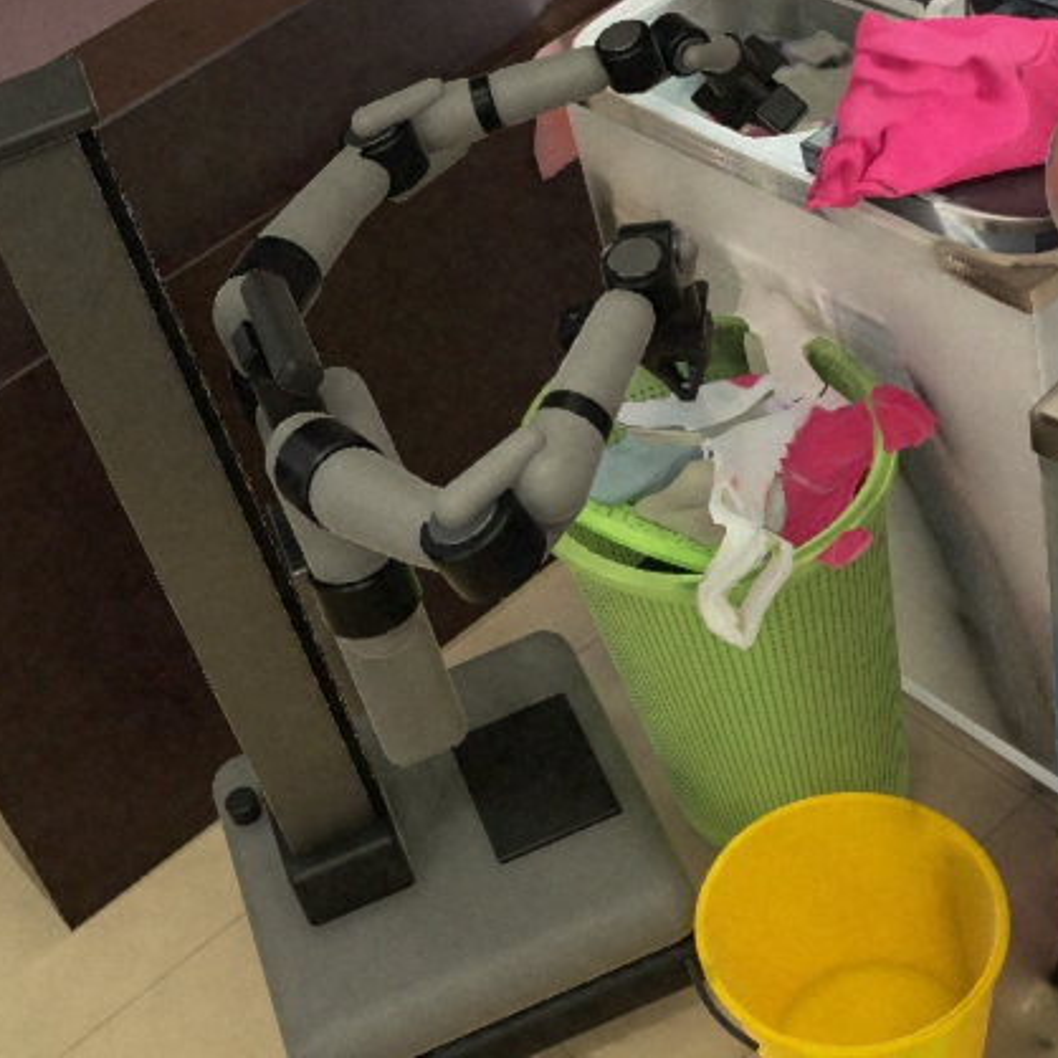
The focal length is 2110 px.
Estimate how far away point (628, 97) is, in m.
2.36
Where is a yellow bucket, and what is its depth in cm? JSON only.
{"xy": [877, 940], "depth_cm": 233.2}
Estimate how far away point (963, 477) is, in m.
2.24
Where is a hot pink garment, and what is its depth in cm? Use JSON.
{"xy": [892, 107], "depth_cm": 204.0}
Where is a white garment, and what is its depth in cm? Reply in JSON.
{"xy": [742, 499], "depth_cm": 199.0}
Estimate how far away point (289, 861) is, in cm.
231.0
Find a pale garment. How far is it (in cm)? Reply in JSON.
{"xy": [793, 380], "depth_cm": 231.1}
